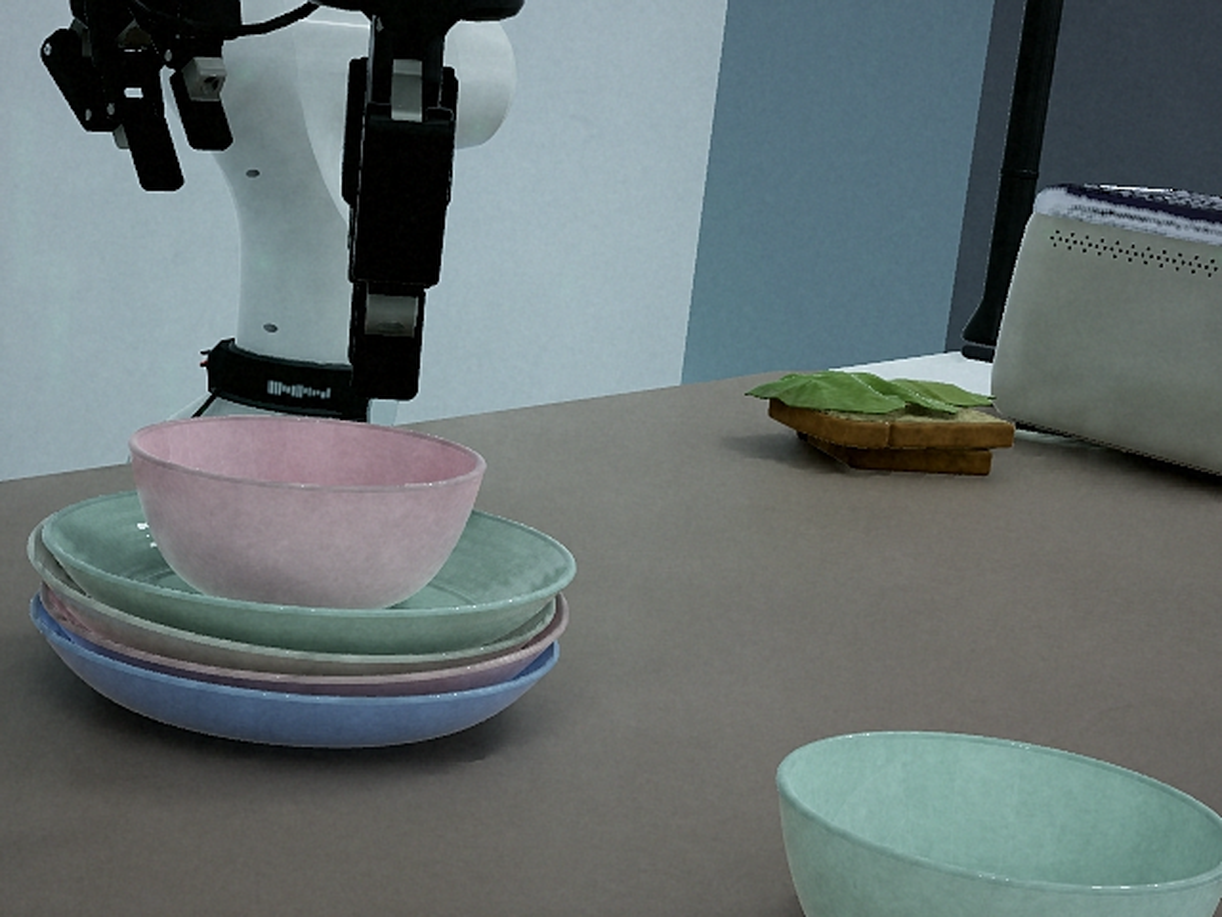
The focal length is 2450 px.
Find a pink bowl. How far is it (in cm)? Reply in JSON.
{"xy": [272, 497], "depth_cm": 86.2}
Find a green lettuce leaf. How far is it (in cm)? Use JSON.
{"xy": [810, 392], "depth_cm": 155.7}
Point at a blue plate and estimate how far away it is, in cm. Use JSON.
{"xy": [275, 726], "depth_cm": 84.9}
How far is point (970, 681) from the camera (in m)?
1.075
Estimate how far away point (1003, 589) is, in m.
1.263
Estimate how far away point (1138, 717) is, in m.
1.048
